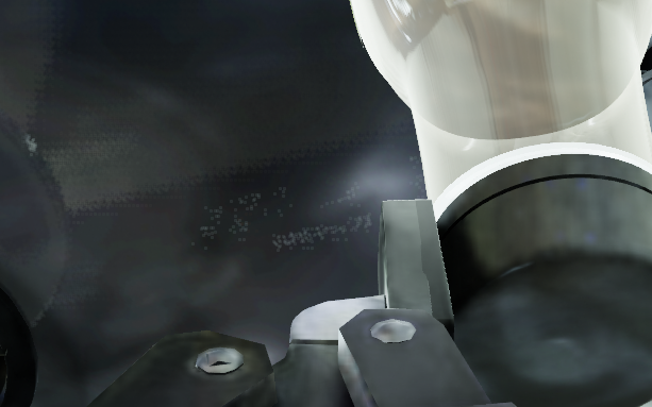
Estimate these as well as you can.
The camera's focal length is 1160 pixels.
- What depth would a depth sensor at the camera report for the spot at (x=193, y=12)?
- 42.3 centimetres
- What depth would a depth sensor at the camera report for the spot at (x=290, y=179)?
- 48.2 centimetres
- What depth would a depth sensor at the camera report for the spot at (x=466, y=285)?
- 15.2 centimetres
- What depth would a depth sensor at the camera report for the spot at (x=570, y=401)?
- 16.6 centimetres
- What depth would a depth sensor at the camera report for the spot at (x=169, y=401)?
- 11.3 centimetres
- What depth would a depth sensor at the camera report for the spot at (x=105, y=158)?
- 47.5 centimetres
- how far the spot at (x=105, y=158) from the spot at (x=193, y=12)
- 8.4 centimetres
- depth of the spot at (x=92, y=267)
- 52.2 centimetres
